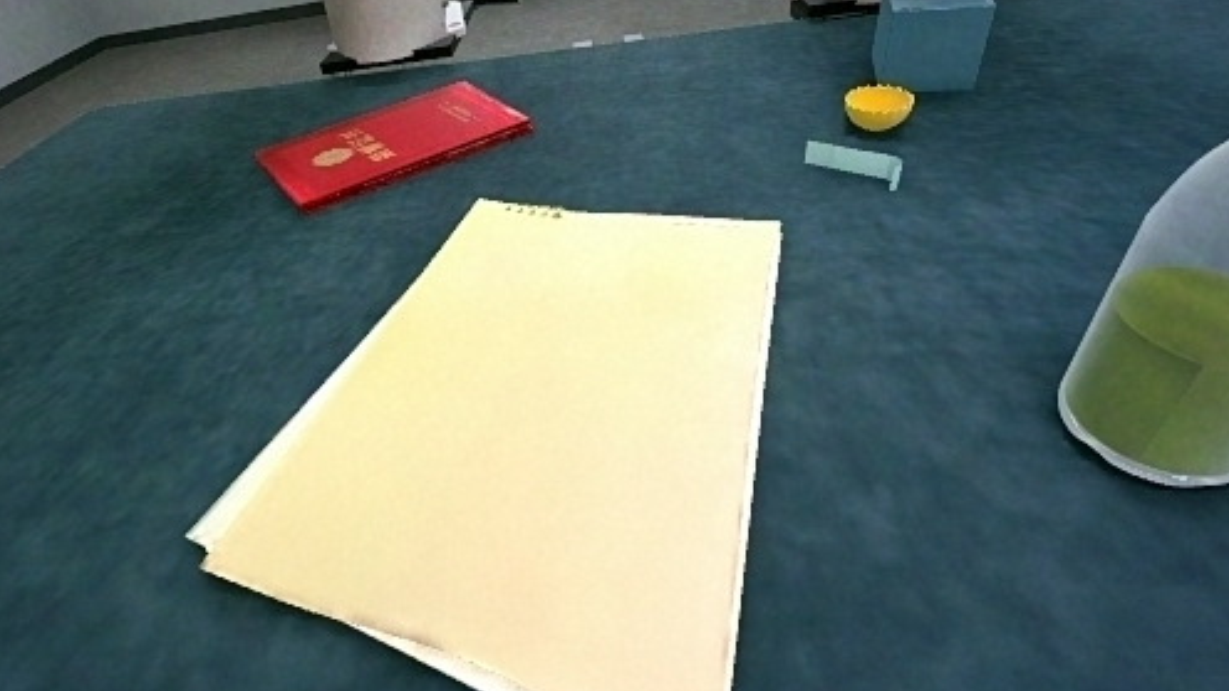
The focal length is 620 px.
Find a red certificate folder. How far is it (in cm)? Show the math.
Location: (481, 120)
Opposite edges: (280, 183), (504, 106)
Apparent size = √((504 − 280)² + (183 − 106)²) = 237 px
Real size ≈ 22.6 cm
Distance = focal length × real size ÷ apparent size = 620 × 22.6 ÷ 237 = 59.1 cm
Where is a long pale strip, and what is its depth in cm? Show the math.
Location: (890, 167)
Opposite edges: (807, 145), (899, 175)
Apparent size = √((899 − 807)² + (175 − 145)²) = 97 px
Real size ≈ 6.6 cm
Distance = focal length × real size ÷ apparent size = 620 × 6.6 ÷ 97 = 42.2 cm
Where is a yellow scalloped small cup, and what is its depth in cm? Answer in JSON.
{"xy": [875, 117], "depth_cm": 47.0}
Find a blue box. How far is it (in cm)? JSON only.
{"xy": [945, 38], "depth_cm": 50.0}
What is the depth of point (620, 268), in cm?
38.5
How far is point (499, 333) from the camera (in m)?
0.364
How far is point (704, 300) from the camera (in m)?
0.350
